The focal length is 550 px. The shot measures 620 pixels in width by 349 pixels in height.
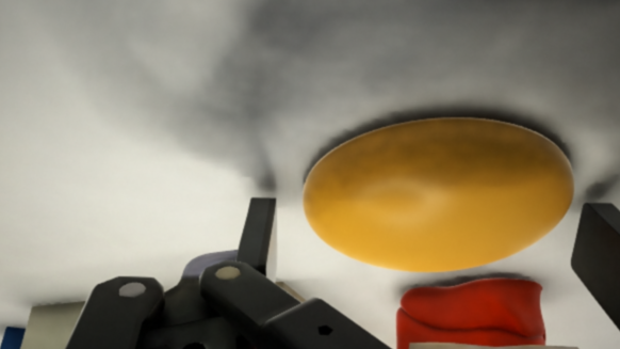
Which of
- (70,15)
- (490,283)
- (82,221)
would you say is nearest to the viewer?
(70,15)

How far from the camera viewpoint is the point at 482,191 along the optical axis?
127mm

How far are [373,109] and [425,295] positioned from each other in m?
0.12

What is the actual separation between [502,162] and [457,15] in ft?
0.13

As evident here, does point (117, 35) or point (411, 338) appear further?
point (411, 338)

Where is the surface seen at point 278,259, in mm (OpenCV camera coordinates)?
(-12, 32, 206)

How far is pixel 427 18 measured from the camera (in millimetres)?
101

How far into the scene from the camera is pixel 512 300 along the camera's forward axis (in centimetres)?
20.9

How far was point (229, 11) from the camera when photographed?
10.1 centimetres

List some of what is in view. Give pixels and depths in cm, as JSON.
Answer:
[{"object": "yellow-orange round disc", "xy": [414, 220], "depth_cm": 13.4}]

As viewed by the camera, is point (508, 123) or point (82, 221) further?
point (82, 221)

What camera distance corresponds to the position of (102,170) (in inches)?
5.95

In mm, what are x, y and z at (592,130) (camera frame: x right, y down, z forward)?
(66, -10, 130)

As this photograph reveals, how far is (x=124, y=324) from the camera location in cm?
9.6

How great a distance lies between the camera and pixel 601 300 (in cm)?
14.3

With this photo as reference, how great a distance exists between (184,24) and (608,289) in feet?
0.39

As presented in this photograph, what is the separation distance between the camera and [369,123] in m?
0.13

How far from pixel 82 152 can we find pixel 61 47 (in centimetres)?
4.0
